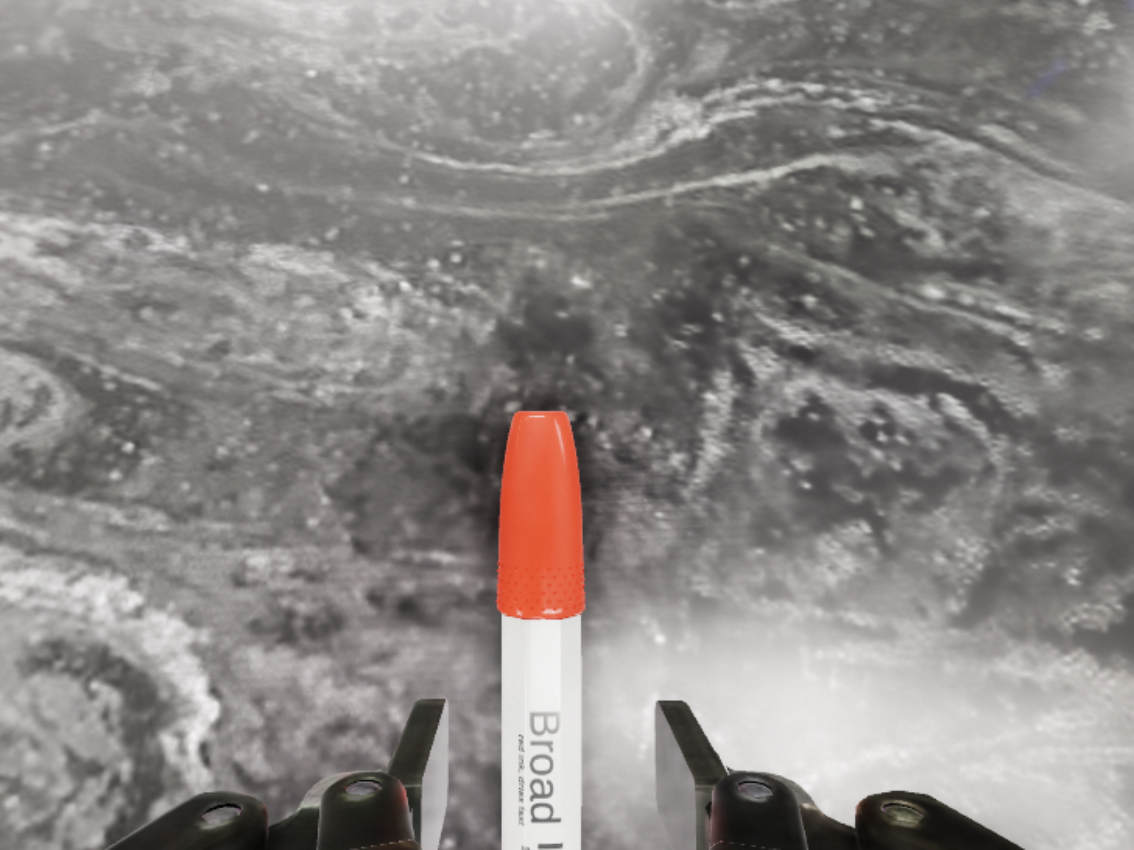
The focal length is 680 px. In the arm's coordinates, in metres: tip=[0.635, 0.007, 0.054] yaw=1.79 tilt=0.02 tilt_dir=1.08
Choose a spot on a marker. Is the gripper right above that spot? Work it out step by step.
Marker: pixel (553, 800)
Going straight down, the gripper lands at: (548, 701)
Offset right in the picture: about 0.002 m
Offset up in the picture: about -0.024 m
Picture right, in the arm's axes = (cos(yaw), sin(yaw)) = (cos(1.79), sin(1.79)) = (-0.217, 0.976)
Picture up, in the arm's axes = (-sin(yaw), cos(yaw)) = (-0.976, -0.217)
Move = offset right * picture right + offset up * picture up = 0.002 * (-0.217, 0.976) + (-0.024) * (-0.976, -0.217) = (0.023, 0.007) m
Goal = tip + move = (0.635, 0.007) + (0.023, 0.007) = (0.658, 0.014) m
Length of the move = sqrt(0.023^2 + 0.007^2) = 0.024 m
Lined up (within 0.02 m)? 0.024 >= 0.02, so no
